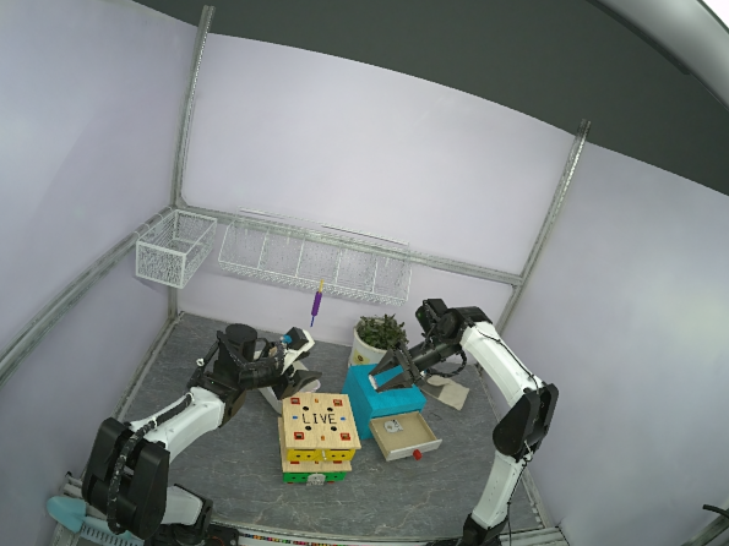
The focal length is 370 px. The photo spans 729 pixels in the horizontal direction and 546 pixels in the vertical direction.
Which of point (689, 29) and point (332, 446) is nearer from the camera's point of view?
point (689, 29)

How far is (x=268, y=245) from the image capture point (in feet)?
3.692

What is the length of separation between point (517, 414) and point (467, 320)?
19.5 cm

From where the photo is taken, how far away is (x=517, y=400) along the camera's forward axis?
0.562 m

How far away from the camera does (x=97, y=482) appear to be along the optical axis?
298 millimetres

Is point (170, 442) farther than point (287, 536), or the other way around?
point (287, 536)

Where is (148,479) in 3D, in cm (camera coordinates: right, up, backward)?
(-23.3, -22.2, -30.7)

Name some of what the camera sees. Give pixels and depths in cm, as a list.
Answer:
- white mesh basket (153,246): 79.5 cm
- yellow box (333,453): 69.4 cm
- wooden board (327,420): 73.5 cm
- light blue shovel (76,507): 48.5 cm
- green box (290,475): 70.8 cm

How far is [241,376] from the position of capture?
61.0 centimetres

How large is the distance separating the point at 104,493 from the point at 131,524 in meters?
0.047

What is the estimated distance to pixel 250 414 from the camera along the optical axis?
909 mm

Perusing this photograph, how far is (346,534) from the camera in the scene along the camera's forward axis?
0.668 meters

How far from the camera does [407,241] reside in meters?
1.128

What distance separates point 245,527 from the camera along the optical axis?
63.2 cm

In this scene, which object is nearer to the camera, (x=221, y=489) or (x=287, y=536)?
(x=287, y=536)

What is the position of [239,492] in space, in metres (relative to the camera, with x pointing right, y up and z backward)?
(-0.282, -0.492, -0.693)

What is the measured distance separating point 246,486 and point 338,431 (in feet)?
0.875

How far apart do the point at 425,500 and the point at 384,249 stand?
28.87 inches
